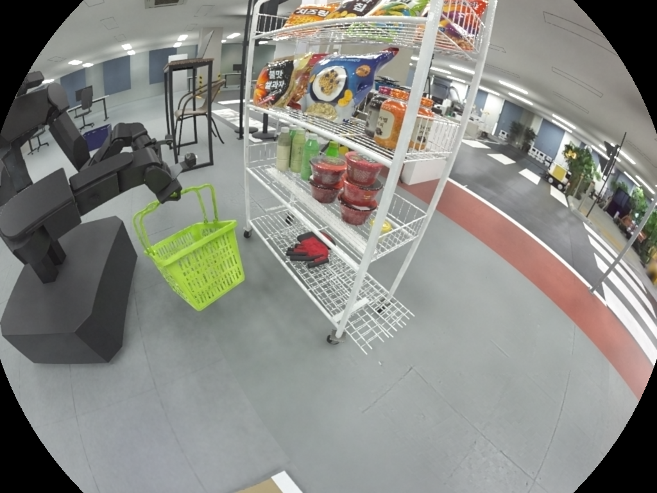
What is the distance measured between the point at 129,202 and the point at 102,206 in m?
0.276

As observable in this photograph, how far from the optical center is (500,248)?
145.7cm

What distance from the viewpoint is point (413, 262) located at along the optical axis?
1.197 metres

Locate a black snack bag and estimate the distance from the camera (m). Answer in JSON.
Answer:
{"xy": [282, 82], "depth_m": 0.645}

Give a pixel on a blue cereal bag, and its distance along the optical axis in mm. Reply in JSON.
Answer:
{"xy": [328, 85], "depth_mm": 590}

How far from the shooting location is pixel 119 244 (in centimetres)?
71.3

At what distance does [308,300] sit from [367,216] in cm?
43.8

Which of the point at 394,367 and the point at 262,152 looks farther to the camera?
the point at 262,152

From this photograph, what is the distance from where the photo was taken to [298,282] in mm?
856

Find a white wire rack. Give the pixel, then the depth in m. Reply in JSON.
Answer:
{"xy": [335, 335], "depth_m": 0.761}

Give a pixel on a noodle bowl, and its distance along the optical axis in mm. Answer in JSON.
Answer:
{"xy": [362, 193], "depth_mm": 622}

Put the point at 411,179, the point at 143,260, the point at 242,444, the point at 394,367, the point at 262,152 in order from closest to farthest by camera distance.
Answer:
the point at 242,444, the point at 394,367, the point at 143,260, the point at 411,179, the point at 262,152

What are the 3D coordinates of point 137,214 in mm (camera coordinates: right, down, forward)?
(-577, -98, 559)

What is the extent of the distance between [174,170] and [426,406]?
1.034 metres

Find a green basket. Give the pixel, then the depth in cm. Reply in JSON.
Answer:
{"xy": [170, 270], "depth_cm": 51.2}

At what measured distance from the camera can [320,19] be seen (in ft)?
1.871

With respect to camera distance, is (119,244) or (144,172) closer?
(144,172)

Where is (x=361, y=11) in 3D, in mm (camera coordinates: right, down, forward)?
(99, -707, 467)

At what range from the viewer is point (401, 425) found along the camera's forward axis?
587 mm

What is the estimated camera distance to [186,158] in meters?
0.491

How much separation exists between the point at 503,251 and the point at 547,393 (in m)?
1.073

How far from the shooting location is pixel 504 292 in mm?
1111
